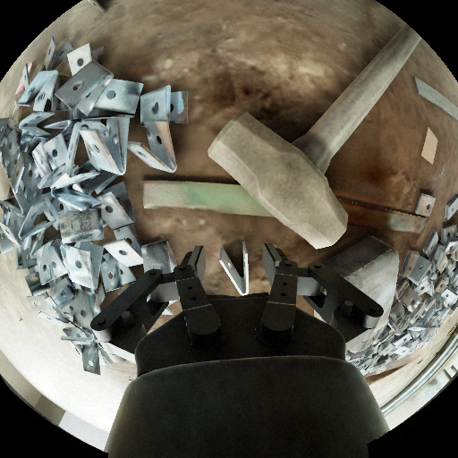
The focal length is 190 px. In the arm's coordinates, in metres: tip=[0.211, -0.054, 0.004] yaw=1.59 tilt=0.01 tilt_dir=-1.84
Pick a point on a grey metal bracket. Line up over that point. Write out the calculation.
Grey metal bracket: at (241, 287)
Spot straight below the gripper: (233, 245)
Error right in the image: about 0.007 m
Error up in the image: about -0.036 m
Image right, in the arm's axes = (cos(yaw), sin(yaw)) = (cos(1.59), sin(1.59)) = (-0.019, 1.000)
Image up, in the arm's axes = (-sin(yaw), cos(yaw)) = (-1.000, -0.019)
Move = error right * image right + error up * image up = 0.007 * (-0.019, 1.000) + (-0.036) * (-1.000, -0.019) = (0.036, 0.008) m
Goal = tip + move = (0.211, -0.054) + (0.036, 0.008) = (0.247, -0.046) m
Length of the move = sqrt(0.036^2 + 0.008^2) = 0.037 m
Lined up already (within 0.02 m)? 0.037 >= 0.02, so no
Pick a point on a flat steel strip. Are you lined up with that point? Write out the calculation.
Flat steel strip: at (208, 192)
Spot straight below the gripper: (233, 245)
Error right in the image: about -0.020 m
Error up in the image: about 0.051 m
Image right, in the arm's axes = (cos(yaw), sin(yaw)) = (cos(1.59), sin(1.59)) = (-0.019, 1.000)
Image up, in the arm's axes = (-sin(yaw), cos(yaw)) = (-1.000, -0.019)
Move = error right * image right + error up * image up = -0.020 * (-0.019, 1.000) + 0.051 * (-1.000, -0.019) = (-0.051, -0.021) m
Goal = tip + move = (0.211, -0.054) + (-0.051, -0.021) = (0.160, -0.075) m
Length of the move = sqrt((-0.051)^2 + (-0.021)^2) = 0.055 m
Lined up (within 0.02 m)? 0.055 >= 0.02, so no
